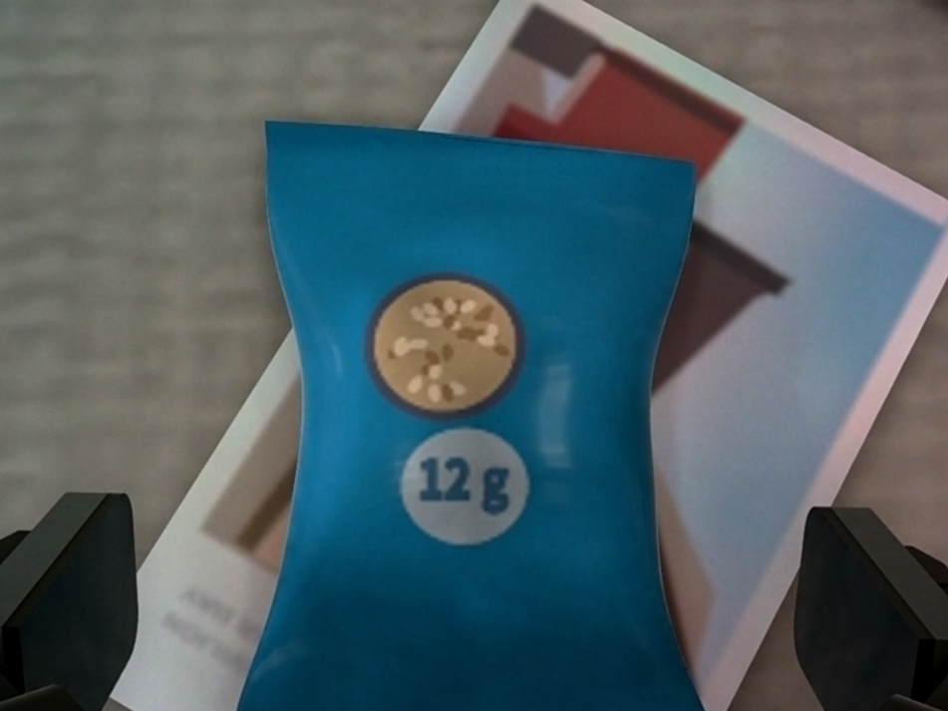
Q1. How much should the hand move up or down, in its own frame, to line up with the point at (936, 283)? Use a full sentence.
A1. The up/down move of the end effector in its own frame that lines it up with the point at (936, 283) is 24 millimetres up.

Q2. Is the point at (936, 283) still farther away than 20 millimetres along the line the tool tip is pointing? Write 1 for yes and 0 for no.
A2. 1

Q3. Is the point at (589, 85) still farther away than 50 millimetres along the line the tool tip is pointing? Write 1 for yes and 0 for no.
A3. 1

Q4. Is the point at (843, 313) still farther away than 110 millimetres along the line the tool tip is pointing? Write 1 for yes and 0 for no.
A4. 0

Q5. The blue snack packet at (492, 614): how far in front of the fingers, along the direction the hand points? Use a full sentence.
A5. The gripper's remaining advance to be level with the blue snack packet is 11 millimetres.

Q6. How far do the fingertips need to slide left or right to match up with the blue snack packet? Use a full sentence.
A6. The lateral shift required before the jaws line up with the blue snack packet is 3 millimetres to the right.

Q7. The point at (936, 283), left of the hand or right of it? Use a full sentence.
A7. In the photo, the point at (936, 283) is found to the right of the gripper.

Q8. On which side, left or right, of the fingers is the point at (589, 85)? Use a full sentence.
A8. To line up with the point at (589, 85), the gripper must shift right.

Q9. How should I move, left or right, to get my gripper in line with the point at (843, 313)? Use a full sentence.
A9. Measured against the claw, the point at (843, 313) lies right.

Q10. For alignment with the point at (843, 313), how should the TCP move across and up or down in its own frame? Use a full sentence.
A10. The sideways and vertical offset from the gripper's axis to the point at (843, 313) is 65 millimetres to the right and 20 millimetres up.

